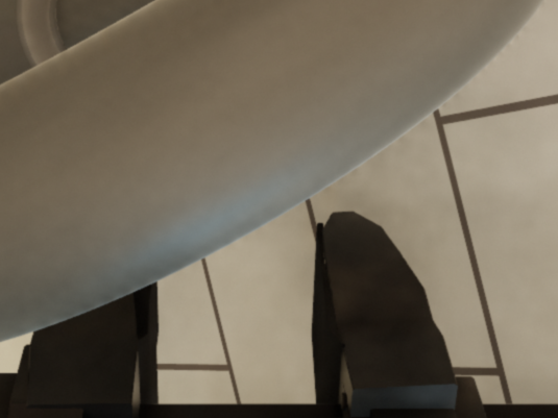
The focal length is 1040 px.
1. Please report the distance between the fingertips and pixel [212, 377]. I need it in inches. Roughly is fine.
3 inches
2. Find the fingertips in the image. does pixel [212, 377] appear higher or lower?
lower
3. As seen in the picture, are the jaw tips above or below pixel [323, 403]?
above
